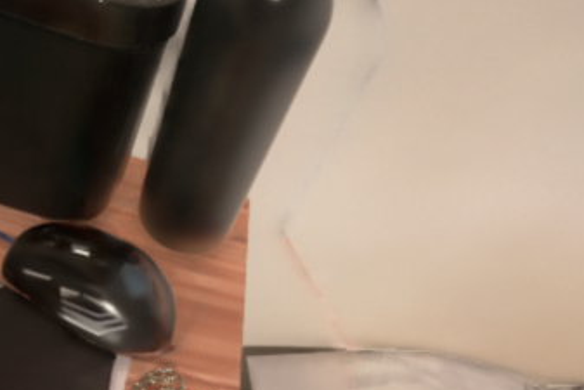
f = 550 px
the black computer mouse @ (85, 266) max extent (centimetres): 12
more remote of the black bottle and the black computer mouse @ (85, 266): black computer mouse
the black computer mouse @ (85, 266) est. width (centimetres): 7
